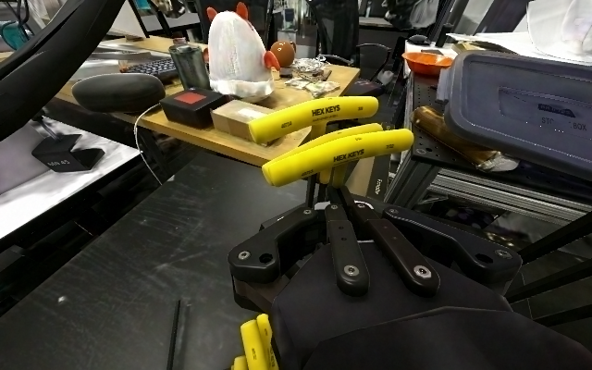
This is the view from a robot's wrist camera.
Would the dark plastic container at pixel (495, 114) remain out ahead of the end effector after it moves 8.9 centimetres forward? Return a boolean.
Answer:
true
Is the dark plastic container at pixel (495, 114) to the gripper's left or to its right?
Answer:
right
For the hand to aim right at the dark plastic container at pixel (495, 114), up or down according to its camera?
Answer:
up
